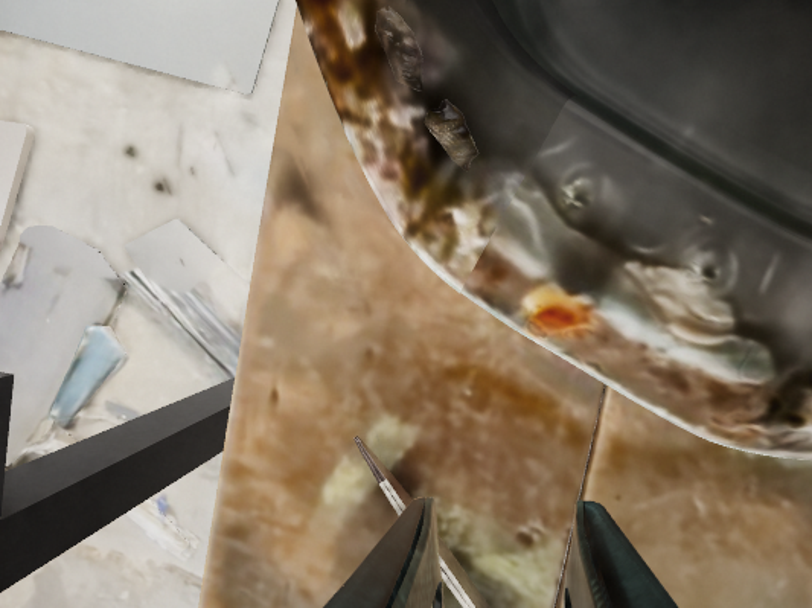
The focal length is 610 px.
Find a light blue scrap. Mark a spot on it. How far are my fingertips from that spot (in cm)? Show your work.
Where the fingertips would meet: at (500, 536), depth ≈ 9.4 cm
Light blue scrap: at (81, 386), depth ≈ 113.7 cm
Ahead = object depth - fingertip depth = 113.7 - 9.4 = 104.3 cm
Right of the fingertips ≈ -76.4 cm
Down from the fingertips ≈ 11.9 cm
Total distance = √(ahead² + right² + down²) = √(104.3² + (-76.4)² + 11.9²) = 129.8 cm
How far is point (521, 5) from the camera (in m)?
0.175
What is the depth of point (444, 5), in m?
0.154
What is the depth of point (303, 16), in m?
0.145
